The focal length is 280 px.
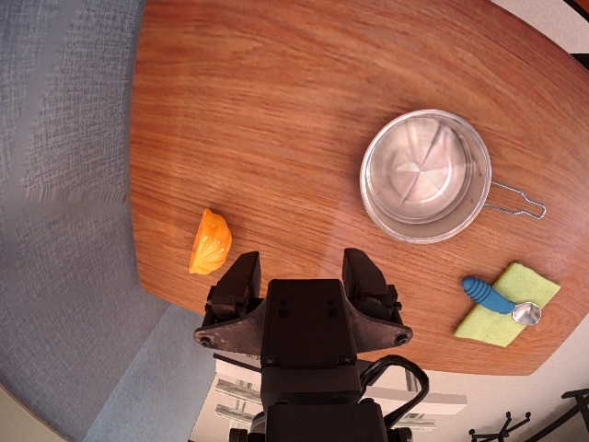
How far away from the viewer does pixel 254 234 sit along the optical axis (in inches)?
9.92

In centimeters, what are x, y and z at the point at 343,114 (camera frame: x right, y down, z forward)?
(3.6, -7.8, 19.2)

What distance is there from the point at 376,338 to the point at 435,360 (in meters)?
0.264

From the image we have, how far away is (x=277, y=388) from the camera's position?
0.067 meters

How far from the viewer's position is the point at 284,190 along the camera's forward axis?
22.8 cm

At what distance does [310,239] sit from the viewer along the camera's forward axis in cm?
24.5

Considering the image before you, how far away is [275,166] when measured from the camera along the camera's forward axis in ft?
0.720

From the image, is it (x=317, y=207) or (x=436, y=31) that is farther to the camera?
(x=317, y=207)

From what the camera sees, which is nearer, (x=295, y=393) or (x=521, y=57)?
(x=295, y=393)

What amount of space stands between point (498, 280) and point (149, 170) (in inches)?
14.34

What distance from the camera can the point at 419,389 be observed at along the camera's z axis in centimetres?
45.5

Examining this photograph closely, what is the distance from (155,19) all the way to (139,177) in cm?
15.1

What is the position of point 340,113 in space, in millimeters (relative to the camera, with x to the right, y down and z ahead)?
(33, -79, 192)

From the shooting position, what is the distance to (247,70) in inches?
7.38

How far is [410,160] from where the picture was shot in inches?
7.78

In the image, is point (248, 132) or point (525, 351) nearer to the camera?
point (248, 132)

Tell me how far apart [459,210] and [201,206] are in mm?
225
